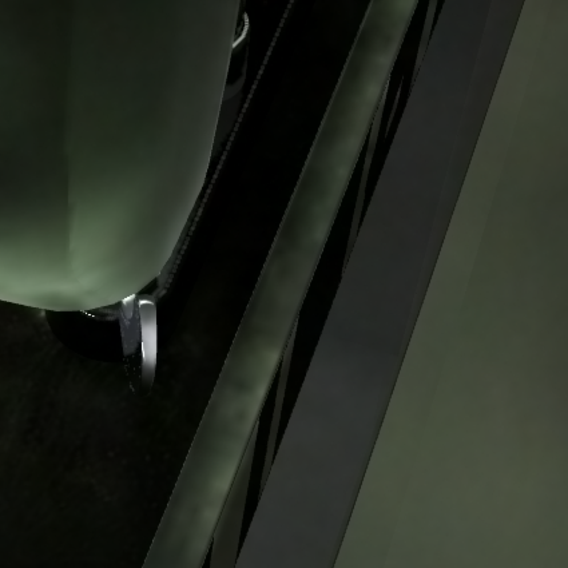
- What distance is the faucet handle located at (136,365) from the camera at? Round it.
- about 63 cm
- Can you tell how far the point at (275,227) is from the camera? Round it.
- about 78 cm
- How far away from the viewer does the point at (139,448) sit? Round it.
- about 71 cm
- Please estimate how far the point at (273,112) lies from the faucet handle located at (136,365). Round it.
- about 22 cm
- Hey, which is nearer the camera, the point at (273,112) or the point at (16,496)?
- the point at (16,496)
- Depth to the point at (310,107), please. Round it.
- about 82 cm
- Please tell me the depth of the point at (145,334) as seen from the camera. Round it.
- about 61 cm
